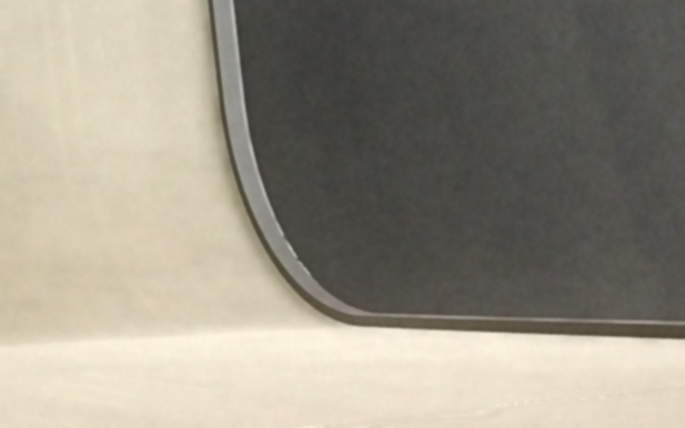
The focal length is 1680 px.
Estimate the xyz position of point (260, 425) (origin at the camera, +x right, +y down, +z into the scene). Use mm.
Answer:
(-6, 16, 127)

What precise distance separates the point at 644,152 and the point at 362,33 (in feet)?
0.292

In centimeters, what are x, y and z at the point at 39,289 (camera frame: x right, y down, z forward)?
(-4.8, 1.2, 26.7)

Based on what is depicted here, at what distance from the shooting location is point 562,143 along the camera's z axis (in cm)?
43.0

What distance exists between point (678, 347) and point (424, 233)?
8.23 inches

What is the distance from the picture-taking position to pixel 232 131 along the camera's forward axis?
0.304 metres

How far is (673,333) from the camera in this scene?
21.2 centimetres

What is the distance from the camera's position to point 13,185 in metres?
0.279

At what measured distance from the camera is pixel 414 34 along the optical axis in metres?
0.412

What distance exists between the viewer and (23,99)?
0.929 ft

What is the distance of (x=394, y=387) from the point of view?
15.1 centimetres

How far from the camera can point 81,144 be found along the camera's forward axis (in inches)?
11.35

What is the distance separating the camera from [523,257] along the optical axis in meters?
0.416

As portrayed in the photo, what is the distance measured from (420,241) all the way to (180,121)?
0.371ft

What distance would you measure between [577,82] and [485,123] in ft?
0.109

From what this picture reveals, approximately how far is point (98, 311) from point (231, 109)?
55 millimetres

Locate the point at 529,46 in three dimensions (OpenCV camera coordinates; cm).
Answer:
(4.7, -4.3, 43.0)
